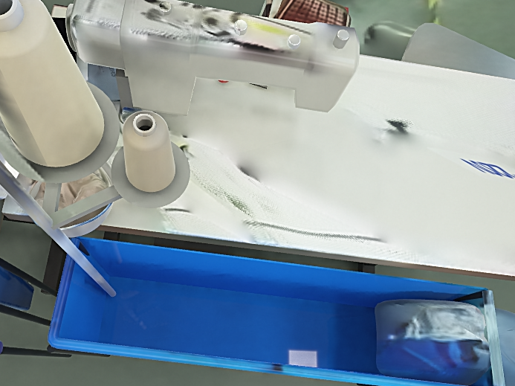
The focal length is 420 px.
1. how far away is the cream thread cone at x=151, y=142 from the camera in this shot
50.9 centimeters
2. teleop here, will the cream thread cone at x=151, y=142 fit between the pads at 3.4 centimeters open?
no
